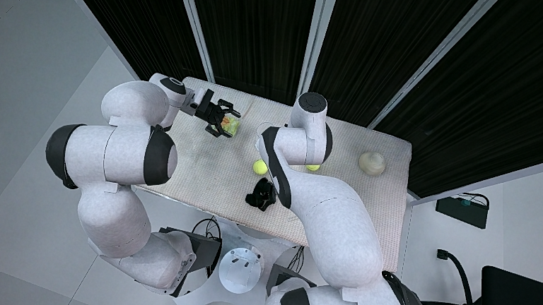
Input: The surface at (x=252, y=205) — depth? Give it in mm. Digits only.
Output: 1074
Input: The black strap @ (x=269, y=188) or the surface at (x=89, y=163), which one's closer?
Output: surface at (x=89, y=163)
Input: Is the surface at (x=358, y=301) more than 700 mm from where the picture was taken? Return a boolean.
Output: false
Input: How far does the camera sit from the surface at (x=220, y=119)? Give it in mm. Digits only.
Output: 975
Input: What's the range from the camera to the surface at (x=79, y=170)? Give it in mm. Digits only.
Output: 445
Input: The surface at (x=162, y=293) — depth? Give it in mm. Digits only.
Output: 936
Input: Need depth of the surface at (x=307, y=218) from the camera. Give it in mm. Digits only.
Output: 421
Input: Between the surface at (x=220, y=119) and the black strap @ (x=269, y=188), how far is it? Give it in mm. Digits only.
Output: 349
